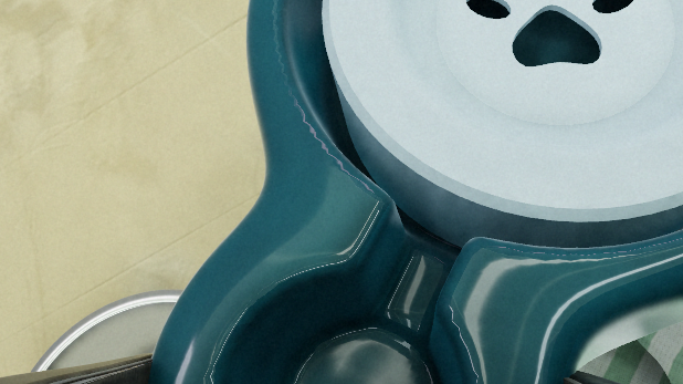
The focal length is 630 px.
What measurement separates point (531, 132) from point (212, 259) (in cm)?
5.9

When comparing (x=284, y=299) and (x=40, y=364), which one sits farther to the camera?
(x=40, y=364)

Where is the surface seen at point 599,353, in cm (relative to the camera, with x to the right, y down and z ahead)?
(4.8, 3.0, 11.2)

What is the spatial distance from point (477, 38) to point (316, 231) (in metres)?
0.053

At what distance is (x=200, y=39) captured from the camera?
347mm

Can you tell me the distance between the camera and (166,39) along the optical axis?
1.149 feet

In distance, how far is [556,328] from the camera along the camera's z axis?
0.088 meters

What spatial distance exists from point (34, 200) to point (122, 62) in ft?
0.279

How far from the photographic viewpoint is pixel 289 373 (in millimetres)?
117

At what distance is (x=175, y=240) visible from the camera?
30.6 centimetres

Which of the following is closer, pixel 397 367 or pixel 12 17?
pixel 397 367

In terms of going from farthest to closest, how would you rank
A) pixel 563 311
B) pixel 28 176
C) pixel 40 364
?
pixel 28 176 > pixel 40 364 > pixel 563 311

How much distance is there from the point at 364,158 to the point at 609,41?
53mm

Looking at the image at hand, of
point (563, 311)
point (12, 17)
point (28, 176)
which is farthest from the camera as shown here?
point (12, 17)

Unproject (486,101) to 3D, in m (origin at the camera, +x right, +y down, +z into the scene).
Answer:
(0.027, -0.017, 0.115)

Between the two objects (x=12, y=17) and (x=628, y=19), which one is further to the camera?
(x=12, y=17)

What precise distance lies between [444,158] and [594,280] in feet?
0.098

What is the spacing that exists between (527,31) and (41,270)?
260mm

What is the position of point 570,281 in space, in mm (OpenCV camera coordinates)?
(34, 13, 90)

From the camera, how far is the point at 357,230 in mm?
98

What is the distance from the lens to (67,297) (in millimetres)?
303

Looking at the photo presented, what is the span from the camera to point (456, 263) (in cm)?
9.4

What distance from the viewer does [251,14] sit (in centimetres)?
11.8
